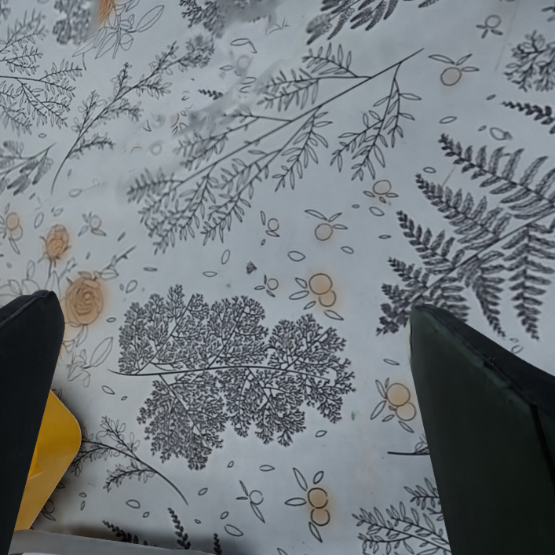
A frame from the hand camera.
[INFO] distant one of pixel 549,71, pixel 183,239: Pixel 183,239.
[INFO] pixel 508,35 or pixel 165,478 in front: Pixel 508,35.
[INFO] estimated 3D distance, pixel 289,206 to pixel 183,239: 62 mm.
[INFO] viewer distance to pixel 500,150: 305 mm.
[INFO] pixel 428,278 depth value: 317 mm.
